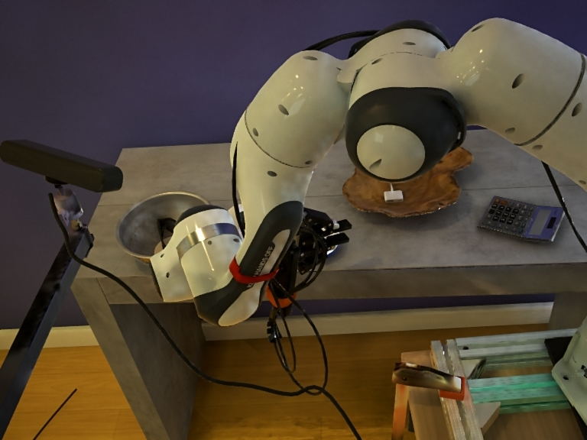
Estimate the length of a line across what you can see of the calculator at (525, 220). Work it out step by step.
True size: about 14.2 cm
Edge pixels: (483, 213), (559, 226)
Size in pixels = sqrt((559 - 483)^2 + (226 - 213)^2) = 77 px
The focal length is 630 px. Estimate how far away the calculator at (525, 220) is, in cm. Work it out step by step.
Depth = focal length * true size / size in pixels = 630 * 14.2 / 77 = 116.2 cm
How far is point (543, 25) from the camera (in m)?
1.348
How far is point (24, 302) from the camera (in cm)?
200.4
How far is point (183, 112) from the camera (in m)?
1.517
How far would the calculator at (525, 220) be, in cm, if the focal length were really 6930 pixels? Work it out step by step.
Depth = focal length * true size / size in pixels = 6930 * 14.2 / 77 = 1278.0 cm
